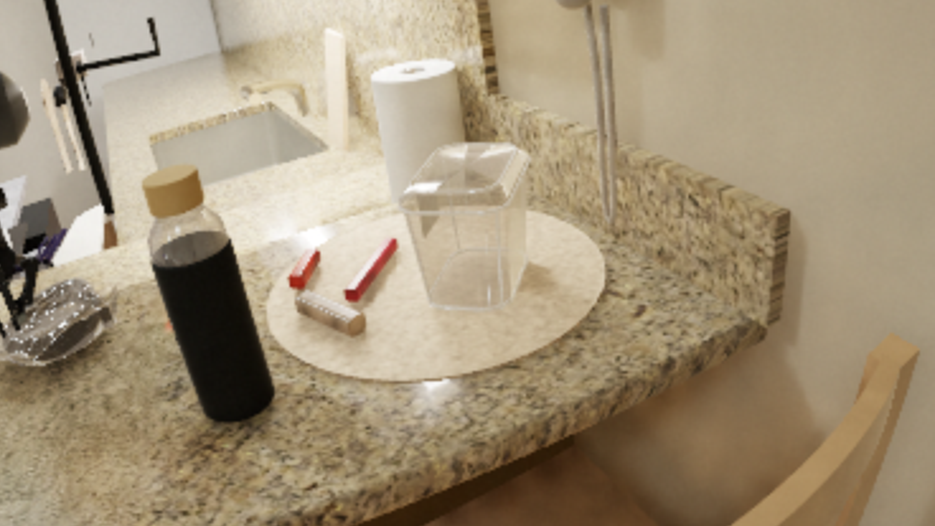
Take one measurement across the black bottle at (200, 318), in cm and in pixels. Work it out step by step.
Real size ≈ 7.0 cm
Edges: (172, 328), (248, 303)
Apparent size = √((248 − 172)² + (328 − 303)²) = 80 px
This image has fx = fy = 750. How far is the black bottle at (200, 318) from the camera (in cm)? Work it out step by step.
Depth = focal length × real size / apparent size = 750 × 7.0 / 80 = 65.6 cm
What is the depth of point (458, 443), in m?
0.60
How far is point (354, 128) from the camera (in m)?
1.73
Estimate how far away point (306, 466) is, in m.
0.60
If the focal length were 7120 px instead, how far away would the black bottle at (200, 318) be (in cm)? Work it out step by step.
Depth = focal length × real size / apparent size = 7120 × 7.0 / 80 = 623.0 cm
